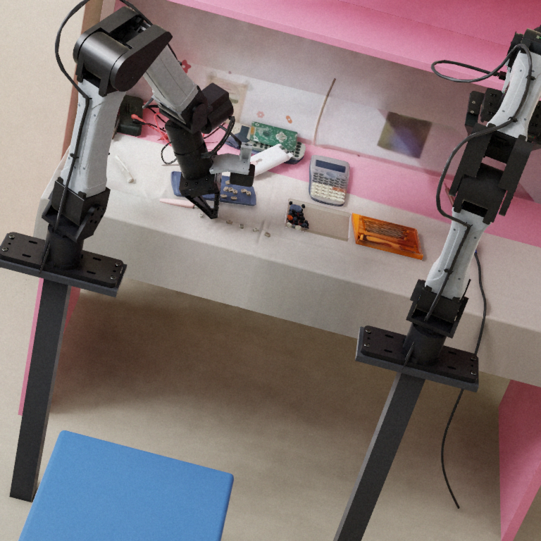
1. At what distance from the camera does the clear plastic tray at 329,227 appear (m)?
2.5
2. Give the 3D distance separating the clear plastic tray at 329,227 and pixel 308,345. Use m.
0.7
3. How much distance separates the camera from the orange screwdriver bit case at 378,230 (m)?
2.5
